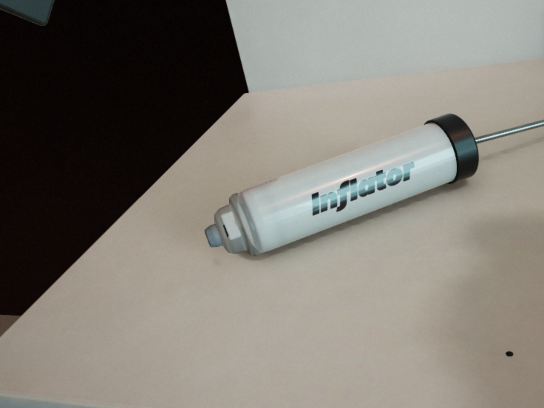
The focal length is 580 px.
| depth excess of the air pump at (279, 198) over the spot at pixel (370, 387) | 0.079 m |
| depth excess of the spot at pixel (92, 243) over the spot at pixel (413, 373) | 1.283 m |
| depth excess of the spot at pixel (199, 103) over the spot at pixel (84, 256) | 0.827 m |
